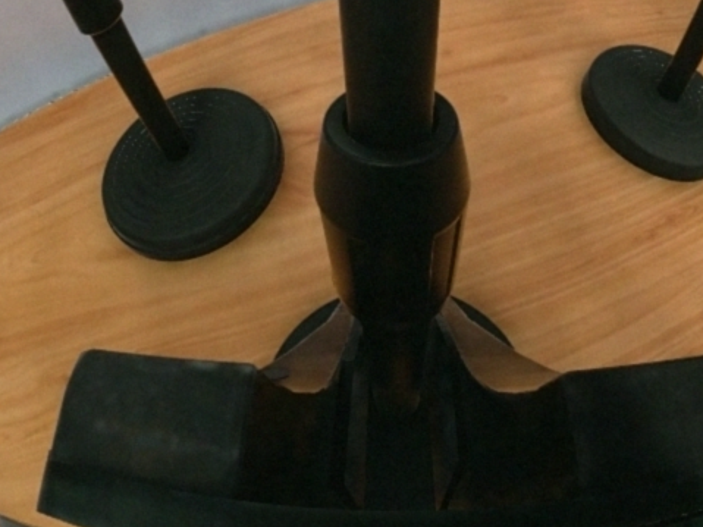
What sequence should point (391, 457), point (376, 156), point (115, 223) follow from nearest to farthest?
point (376, 156) < point (391, 457) < point (115, 223)

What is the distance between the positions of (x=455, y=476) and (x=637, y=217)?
0.202m

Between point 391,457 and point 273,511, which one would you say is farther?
point 391,457

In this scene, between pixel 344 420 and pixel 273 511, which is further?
pixel 344 420

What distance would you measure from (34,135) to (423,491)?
0.366 m

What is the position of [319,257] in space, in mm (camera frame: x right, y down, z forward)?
(-16, -3, 233)

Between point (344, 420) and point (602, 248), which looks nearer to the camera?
point (344, 420)

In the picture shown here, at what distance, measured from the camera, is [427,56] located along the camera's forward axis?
4.8 cm

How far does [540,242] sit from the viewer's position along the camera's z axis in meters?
0.222

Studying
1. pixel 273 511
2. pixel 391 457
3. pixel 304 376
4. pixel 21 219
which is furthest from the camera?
pixel 21 219

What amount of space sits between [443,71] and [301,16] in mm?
124

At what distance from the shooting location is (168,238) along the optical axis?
0.741 feet

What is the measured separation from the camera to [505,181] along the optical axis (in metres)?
0.239

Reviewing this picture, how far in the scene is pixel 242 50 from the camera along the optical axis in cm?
30.8

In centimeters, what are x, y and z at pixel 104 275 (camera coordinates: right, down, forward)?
(-14.2, 0.9, 24.4)

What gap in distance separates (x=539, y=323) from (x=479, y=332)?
0.401 feet

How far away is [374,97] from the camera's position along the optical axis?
51 mm

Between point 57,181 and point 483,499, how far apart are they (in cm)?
32.5

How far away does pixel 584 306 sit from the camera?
0.205 meters

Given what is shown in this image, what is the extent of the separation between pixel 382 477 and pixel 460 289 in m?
0.098

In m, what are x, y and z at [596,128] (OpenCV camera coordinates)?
(0.145, -0.079, 0.242)

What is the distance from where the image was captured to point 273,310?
224mm

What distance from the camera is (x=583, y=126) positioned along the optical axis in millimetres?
248
